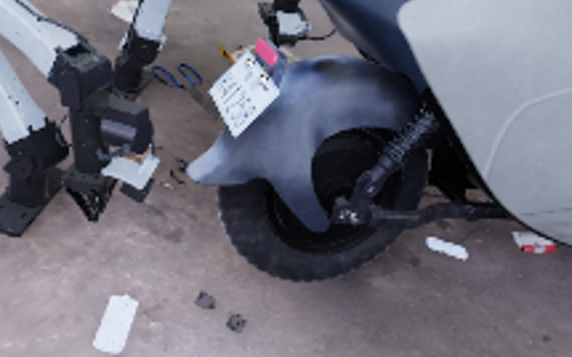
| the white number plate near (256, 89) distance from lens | 101 cm |
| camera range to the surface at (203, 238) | 125 cm |
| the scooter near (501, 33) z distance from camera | 93 cm |
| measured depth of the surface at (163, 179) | 136 cm |
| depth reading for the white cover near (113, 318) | 103 cm |
